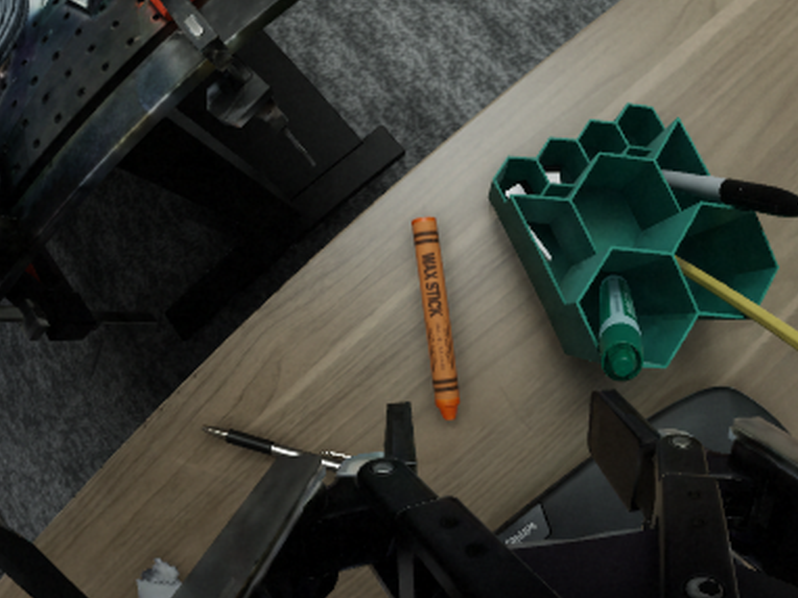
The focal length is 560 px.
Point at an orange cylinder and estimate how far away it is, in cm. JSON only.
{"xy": [427, 231], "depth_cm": 31.2}
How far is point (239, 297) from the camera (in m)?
1.109
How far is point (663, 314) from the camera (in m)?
0.271
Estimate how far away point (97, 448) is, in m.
1.153
